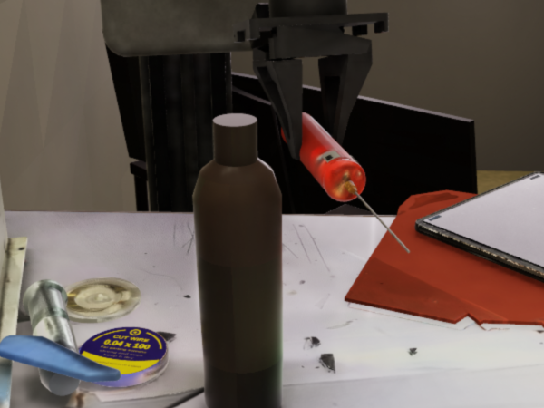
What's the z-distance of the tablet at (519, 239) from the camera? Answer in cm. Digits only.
58.6
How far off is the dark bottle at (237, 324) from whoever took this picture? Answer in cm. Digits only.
38.7
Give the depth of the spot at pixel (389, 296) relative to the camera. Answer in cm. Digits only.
52.8
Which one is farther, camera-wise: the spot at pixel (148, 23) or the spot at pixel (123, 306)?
spot at pixel (148, 23)
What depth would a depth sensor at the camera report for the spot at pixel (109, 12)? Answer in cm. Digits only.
75.5
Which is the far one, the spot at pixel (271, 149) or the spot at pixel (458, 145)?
spot at pixel (271, 149)
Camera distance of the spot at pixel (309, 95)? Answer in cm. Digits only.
139.2
